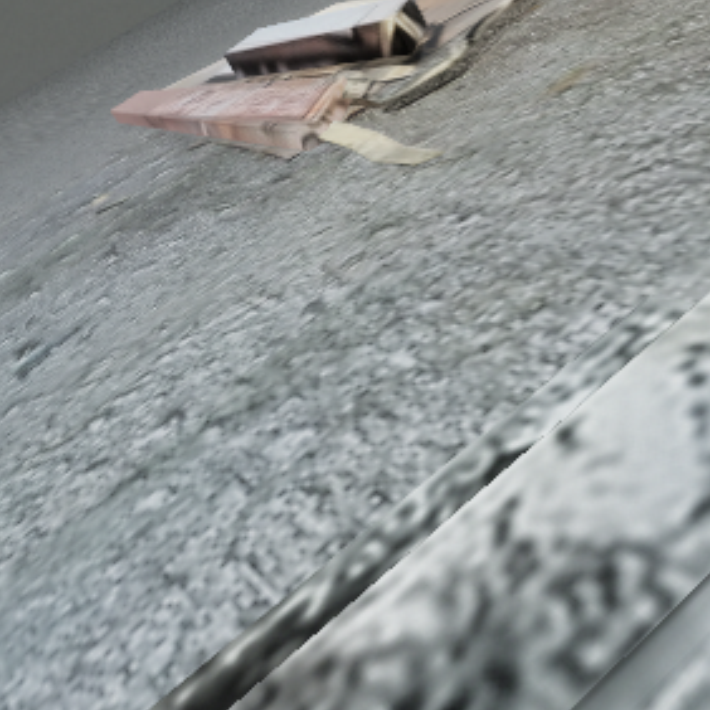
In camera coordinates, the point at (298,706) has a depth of 110 mm.
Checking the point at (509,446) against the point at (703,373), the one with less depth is the point at (703,373).
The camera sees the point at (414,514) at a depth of 144 mm.
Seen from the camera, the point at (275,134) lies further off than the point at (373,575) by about 641 mm.
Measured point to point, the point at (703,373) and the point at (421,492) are 53 mm apart.
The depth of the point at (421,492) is 147 mm.
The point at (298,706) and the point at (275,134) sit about 709 mm from each other.
